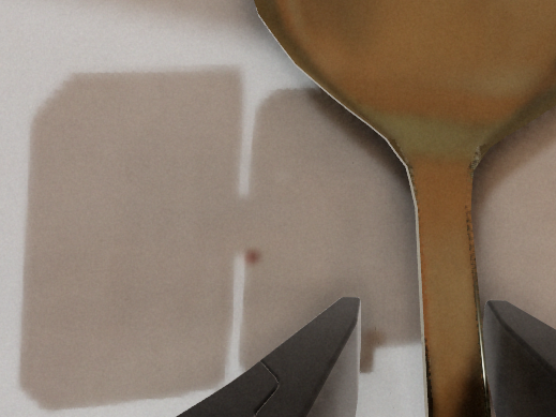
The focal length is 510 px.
Can you tell how far the spot at pixel (90, 127) is from the camera (centimeters)? Roughly is fine.
=> The depth is 12 centimeters.
Does the spot at pixel (528, 86) lie beyond 20 centimeters of the camera? (yes/no)
=> no
depth of the spot at pixel (35, 63)
(Unit: centimeters) Roughly is fine.
=> Around 12 centimeters.
The spot at pixel (216, 243) — depth (centimeters)? Roughly is fine.
=> The camera is 12 centimeters from the spot at pixel (216, 243).
camera to the spot at pixel (506, 236) distance pls
(Unit: centimeters) Roughly is fine.
=> It's about 12 centimeters away.
What distance separates the spot at pixel (156, 31) from the camera (centimeters)? Roughly is fine.
=> The spot at pixel (156, 31) sits about 12 centimeters away.
